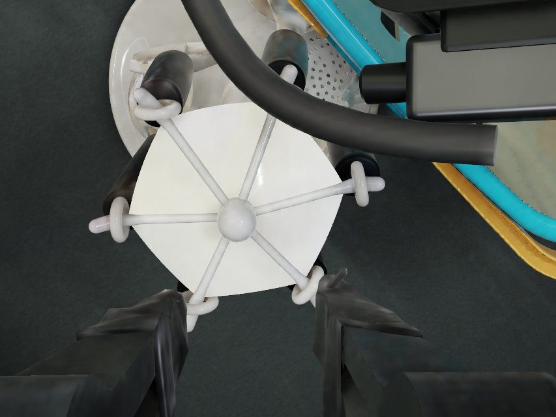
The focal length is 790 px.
From the lens, the surface at (178, 313) is about 0.158 m away.
In camera coordinates, the surface at (527, 392) has a depth of 0.097 m.
From the surface at (527, 392) to the surface at (178, 313) it is 0.079 m.
The surface at (133, 315) sits 0.146 m from the camera.
Between the surface at (118, 76) and the surface at (288, 71), the greater distance from the camera belongs to the surface at (118, 76).
Between the surface at (70, 324) and the surface at (540, 4), the one closer to the camera is the surface at (540, 4).
Straight-line distance, the surface at (118, 76) to the surface at (288, 71): 0.207 m.
